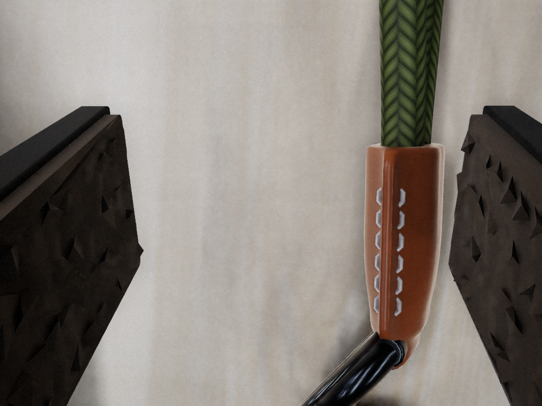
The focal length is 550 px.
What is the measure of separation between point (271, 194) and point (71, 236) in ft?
0.193

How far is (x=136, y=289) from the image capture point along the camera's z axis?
120 millimetres

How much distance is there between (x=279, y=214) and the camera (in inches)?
4.57

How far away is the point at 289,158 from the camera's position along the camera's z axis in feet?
0.376

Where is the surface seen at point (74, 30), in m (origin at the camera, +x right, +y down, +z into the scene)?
(-0.040, -0.035, 0.113)

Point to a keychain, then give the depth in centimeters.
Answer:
[396,240], 8.8 centimeters

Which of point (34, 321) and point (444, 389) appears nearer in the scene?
point (34, 321)

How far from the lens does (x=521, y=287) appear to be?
5.5cm

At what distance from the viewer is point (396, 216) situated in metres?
0.087

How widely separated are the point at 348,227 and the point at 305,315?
0.84 inches

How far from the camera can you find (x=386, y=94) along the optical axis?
8.9cm

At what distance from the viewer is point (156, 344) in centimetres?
12.1

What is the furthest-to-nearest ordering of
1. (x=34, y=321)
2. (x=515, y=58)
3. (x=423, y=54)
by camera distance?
1. (x=515, y=58)
2. (x=423, y=54)
3. (x=34, y=321)

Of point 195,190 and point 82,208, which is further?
point 195,190

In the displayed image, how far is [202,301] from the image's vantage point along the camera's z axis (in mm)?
119

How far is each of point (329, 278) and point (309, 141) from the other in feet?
0.096

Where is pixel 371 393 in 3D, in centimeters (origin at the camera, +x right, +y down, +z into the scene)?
(2.2, 4.1, 12.0)

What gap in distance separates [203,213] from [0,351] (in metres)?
0.072
